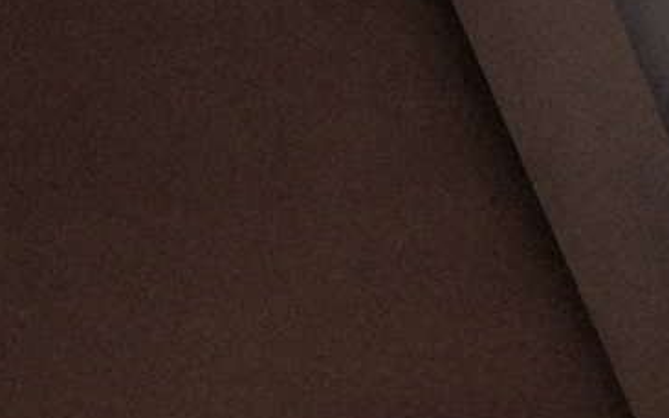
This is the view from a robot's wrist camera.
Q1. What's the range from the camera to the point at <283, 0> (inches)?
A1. 8.6 inches

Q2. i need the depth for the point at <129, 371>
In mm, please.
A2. 243 millimetres

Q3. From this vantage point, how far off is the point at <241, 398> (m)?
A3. 0.244 metres

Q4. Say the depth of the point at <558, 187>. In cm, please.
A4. 21.2 centimetres

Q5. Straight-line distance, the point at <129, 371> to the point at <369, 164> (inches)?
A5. 2.1 inches

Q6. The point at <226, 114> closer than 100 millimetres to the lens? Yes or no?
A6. no

